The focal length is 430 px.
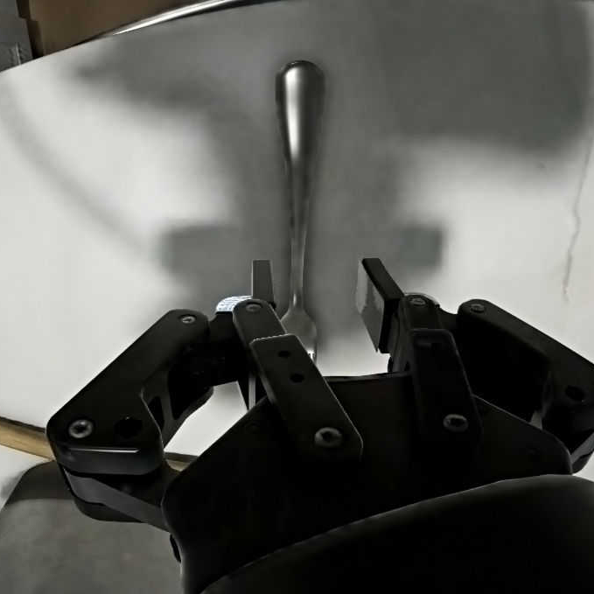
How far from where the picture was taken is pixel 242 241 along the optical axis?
0.686 ft

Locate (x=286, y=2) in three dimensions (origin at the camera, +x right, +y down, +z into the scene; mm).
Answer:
(-1, -130, 158)

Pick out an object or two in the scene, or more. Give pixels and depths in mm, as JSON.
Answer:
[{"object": "metal fork", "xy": [305, 129], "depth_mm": 183}, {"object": "wooden spoon", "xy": [38, 443], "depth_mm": 246}]

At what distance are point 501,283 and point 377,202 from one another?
0.10m

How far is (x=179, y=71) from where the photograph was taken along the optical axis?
16.7 centimetres

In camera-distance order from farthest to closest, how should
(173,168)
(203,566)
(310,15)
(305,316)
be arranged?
1. (305,316)
2. (173,168)
3. (310,15)
4. (203,566)

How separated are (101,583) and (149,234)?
0.653ft

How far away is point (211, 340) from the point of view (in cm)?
11.8

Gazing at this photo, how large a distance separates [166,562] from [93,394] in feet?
0.63

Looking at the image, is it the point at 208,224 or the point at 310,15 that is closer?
the point at 310,15

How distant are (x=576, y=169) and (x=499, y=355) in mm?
162

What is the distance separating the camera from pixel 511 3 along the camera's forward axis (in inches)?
6.47

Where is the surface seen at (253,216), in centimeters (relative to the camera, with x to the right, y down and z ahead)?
(-2.1, -3.9, 20.4)

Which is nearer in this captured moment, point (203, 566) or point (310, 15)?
point (203, 566)

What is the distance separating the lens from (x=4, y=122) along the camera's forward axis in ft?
0.54

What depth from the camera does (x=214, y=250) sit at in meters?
0.21

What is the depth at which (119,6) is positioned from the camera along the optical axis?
82.9 cm

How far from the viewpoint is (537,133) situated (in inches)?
7.81
